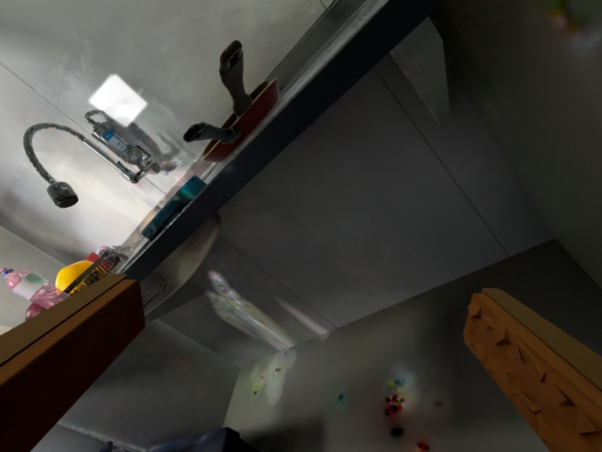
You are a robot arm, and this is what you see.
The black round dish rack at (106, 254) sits 1049 millimeters from the camera.
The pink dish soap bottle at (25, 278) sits 756 millimeters from the camera.
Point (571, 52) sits 210 millimeters from the camera.
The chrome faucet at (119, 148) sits 836 millimeters from the camera.
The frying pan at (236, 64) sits 407 millimeters from the camera.
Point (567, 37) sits 204 millimeters from the camera.
